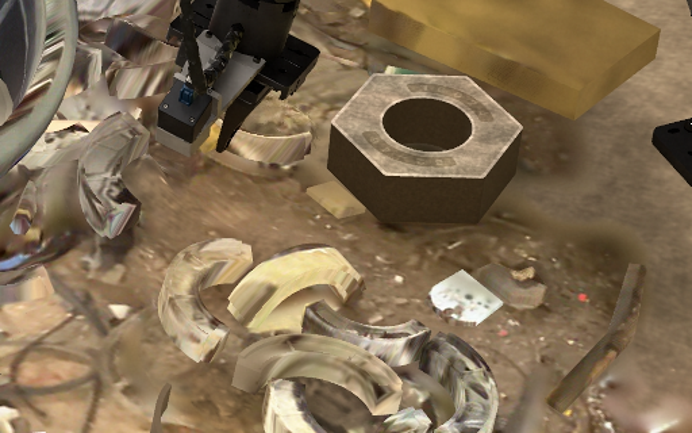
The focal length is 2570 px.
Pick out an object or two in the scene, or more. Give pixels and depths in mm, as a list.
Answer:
- flat white fragment (468,309): 1881 mm
- bent brown strip (589,366): 1839 mm
- hexagonal metal block (468,165): 1946 mm
- beige half ring (203,269): 1831 mm

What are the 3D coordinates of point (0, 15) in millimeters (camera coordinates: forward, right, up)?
(1743, -234, 136)

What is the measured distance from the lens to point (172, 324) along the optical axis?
1793 mm

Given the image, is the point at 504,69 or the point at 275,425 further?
the point at 504,69

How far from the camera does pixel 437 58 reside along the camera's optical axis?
2.13 m

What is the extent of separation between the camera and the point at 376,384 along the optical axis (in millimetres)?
1773

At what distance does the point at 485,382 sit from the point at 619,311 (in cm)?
14.6

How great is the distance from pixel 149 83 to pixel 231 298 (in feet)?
0.72

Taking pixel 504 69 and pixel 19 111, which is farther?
pixel 504 69

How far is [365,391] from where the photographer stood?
1784mm

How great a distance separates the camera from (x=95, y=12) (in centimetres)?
201.0

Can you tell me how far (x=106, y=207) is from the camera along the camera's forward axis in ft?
6.05

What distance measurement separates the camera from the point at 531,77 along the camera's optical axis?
81.93 inches

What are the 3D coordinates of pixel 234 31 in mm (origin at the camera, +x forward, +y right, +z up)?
(1841, -80, 132)

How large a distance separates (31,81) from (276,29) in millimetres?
262

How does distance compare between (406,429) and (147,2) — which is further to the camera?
(147,2)

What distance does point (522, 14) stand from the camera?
7.018 feet

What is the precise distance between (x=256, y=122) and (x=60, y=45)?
0.38 meters
